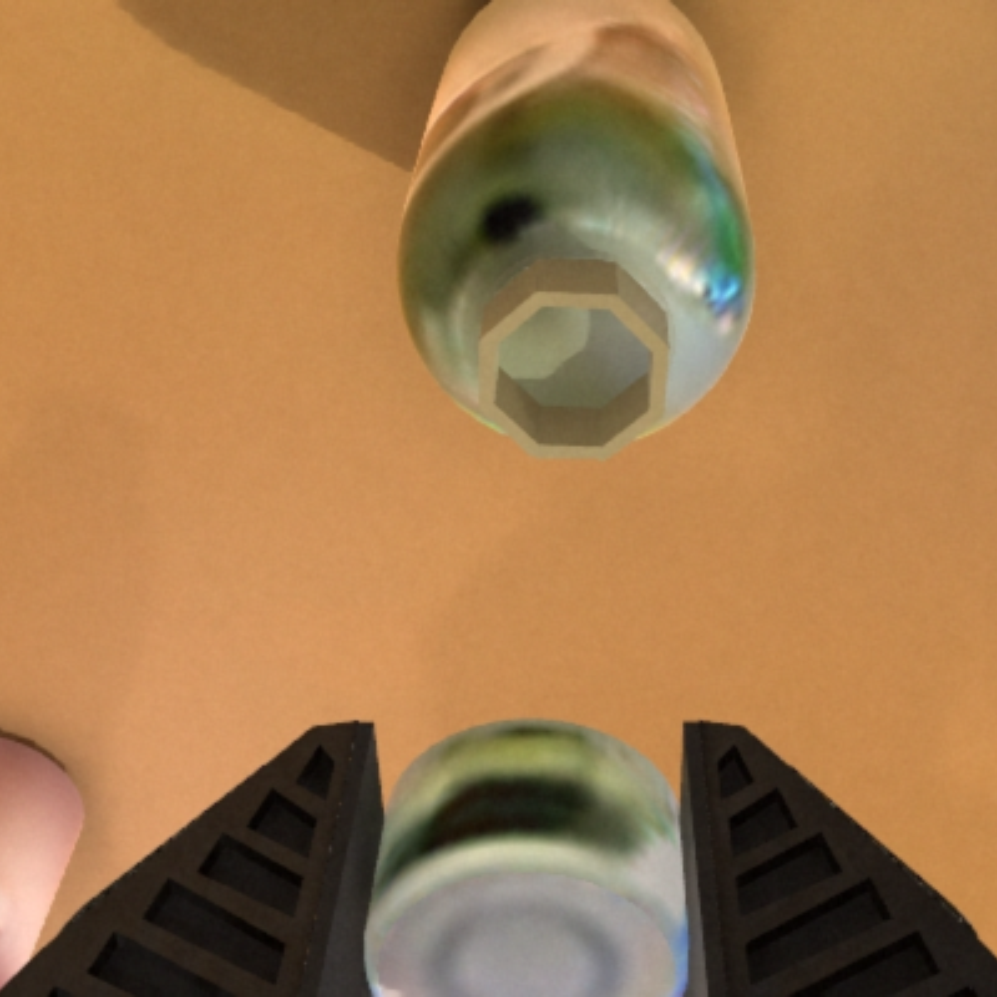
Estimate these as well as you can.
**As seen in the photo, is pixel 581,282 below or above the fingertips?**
In the photo, pixel 581,282 is above the fingertips.

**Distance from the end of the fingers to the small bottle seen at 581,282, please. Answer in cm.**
The small bottle seen at 581,282 is 5.0 cm away.

